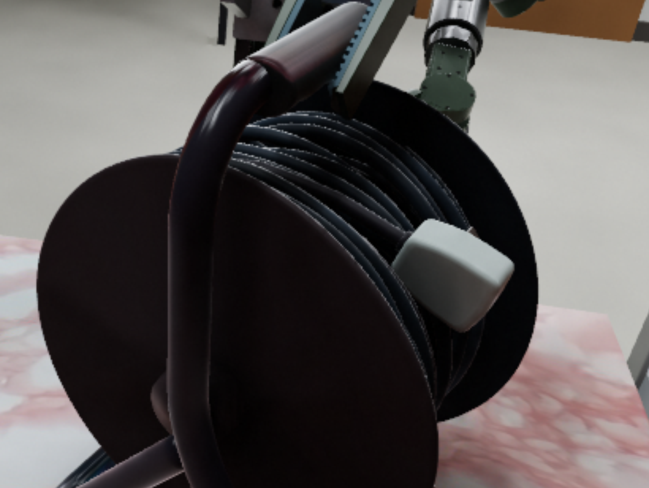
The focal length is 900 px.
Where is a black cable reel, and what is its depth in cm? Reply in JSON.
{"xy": [190, 336], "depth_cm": 36.8}
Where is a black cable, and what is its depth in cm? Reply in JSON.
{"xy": [450, 281], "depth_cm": 39.0}
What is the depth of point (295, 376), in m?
0.40
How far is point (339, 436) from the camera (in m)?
0.40
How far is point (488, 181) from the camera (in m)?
0.45
